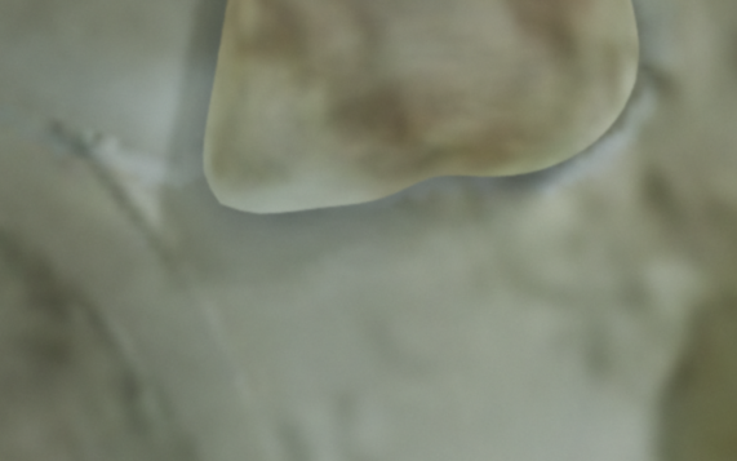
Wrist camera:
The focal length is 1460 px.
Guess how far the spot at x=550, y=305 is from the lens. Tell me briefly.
Around 18.9 cm.

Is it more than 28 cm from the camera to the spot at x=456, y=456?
no

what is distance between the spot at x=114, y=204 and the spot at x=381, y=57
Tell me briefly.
Around 4.3 cm.

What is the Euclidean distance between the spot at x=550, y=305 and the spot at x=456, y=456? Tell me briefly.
I'd say 2.3 cm.

